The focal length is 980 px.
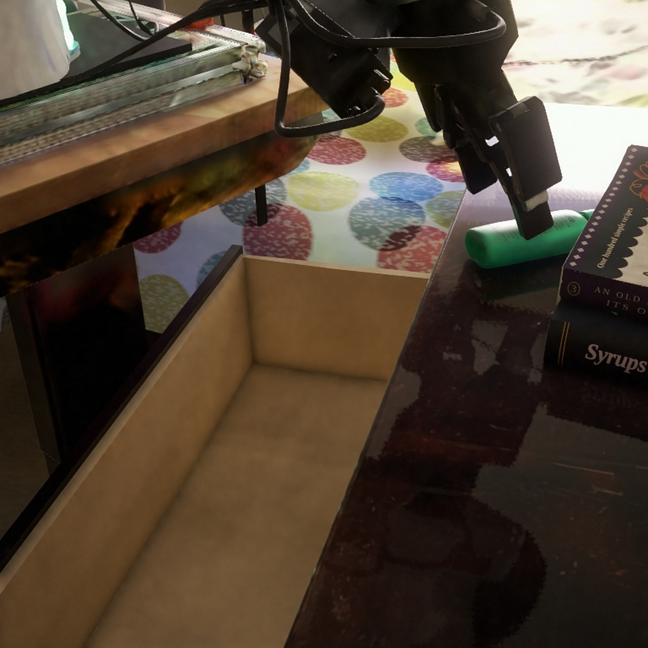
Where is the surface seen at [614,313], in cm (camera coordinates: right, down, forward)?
(16.3, -0.6, 55.3)

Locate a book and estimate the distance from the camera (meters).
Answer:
(601, 354), 0.544 meters

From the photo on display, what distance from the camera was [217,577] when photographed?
2.689ft

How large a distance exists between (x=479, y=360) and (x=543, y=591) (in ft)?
0.583

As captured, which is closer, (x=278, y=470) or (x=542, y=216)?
(x=542, y=216)

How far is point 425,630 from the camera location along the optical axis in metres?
0.401

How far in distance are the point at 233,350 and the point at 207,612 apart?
12.38 inches

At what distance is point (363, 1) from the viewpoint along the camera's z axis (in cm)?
56.6

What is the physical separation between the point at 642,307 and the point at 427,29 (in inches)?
7.69

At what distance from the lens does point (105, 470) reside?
76.3cm

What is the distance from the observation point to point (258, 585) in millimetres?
811

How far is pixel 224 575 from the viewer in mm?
821

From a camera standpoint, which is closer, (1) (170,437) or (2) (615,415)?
(2) (615,415)

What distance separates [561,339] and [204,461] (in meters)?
0.486

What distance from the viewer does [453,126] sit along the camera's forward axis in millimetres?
651

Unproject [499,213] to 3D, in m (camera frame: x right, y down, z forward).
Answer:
(0.132, -0.082, 0.737)

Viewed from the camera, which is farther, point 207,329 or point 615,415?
point 207,329

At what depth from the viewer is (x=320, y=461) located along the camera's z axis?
37.16 inches
